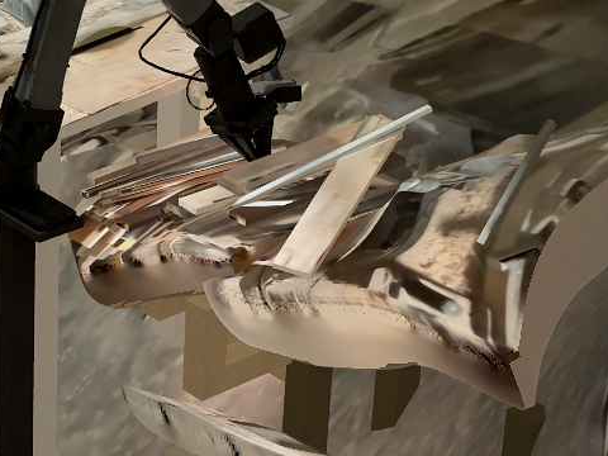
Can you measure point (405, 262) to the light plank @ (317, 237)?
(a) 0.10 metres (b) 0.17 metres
(b)
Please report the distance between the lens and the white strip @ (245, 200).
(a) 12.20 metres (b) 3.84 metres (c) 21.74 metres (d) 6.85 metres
(b)
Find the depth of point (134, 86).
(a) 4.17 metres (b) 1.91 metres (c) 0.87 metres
(a)
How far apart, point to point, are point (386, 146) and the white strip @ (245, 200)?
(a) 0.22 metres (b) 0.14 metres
(a)
